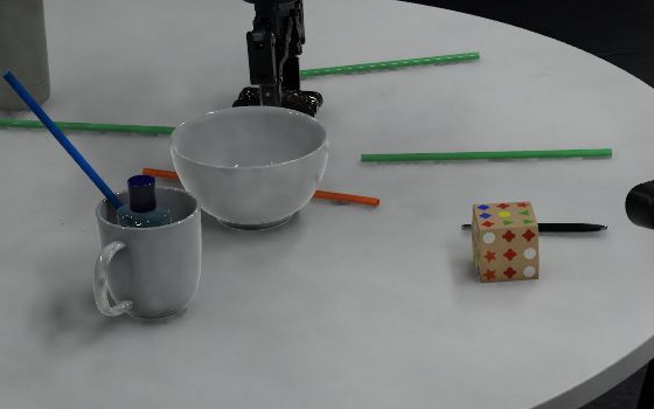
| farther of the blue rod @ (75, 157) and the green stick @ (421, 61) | green stick |
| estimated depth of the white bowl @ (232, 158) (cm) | 267 |
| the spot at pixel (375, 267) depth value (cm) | 251 |
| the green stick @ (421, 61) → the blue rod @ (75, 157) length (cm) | 64 |
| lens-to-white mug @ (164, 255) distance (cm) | 239 |
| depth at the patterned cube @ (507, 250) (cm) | 246 |
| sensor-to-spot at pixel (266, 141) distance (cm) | 266 |
